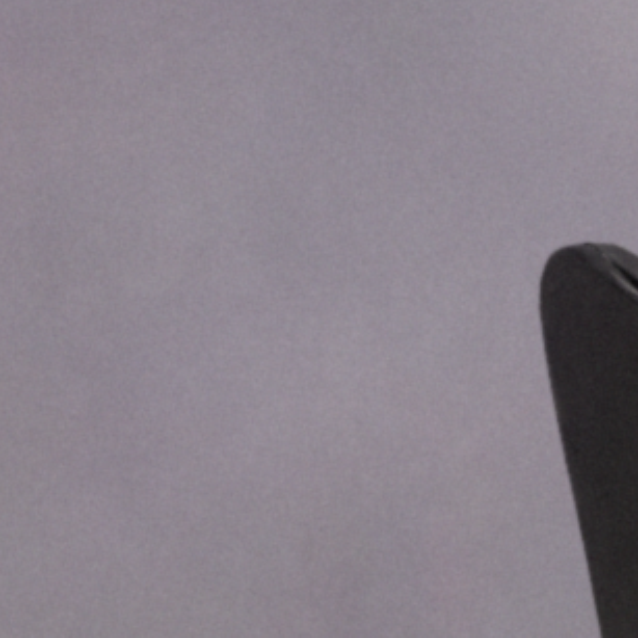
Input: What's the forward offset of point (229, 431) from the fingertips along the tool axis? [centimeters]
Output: 16.9
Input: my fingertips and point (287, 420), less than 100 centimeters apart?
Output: yep
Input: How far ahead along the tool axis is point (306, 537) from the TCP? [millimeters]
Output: 119
